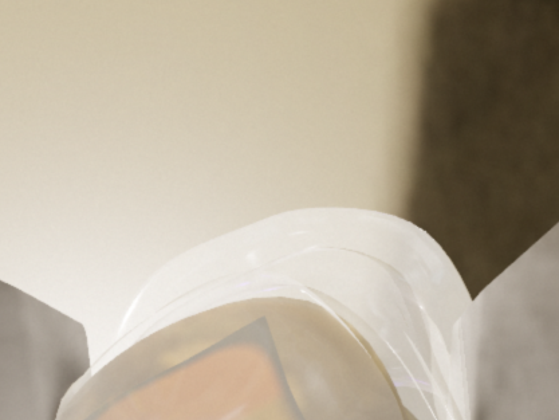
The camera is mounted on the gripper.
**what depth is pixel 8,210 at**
22.3 centimetres

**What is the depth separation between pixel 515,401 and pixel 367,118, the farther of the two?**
16.1 centimetres

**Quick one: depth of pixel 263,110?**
22.3 centimetres

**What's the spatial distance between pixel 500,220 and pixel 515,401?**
16.1 centimetres

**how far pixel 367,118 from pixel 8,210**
7.5 centimetres

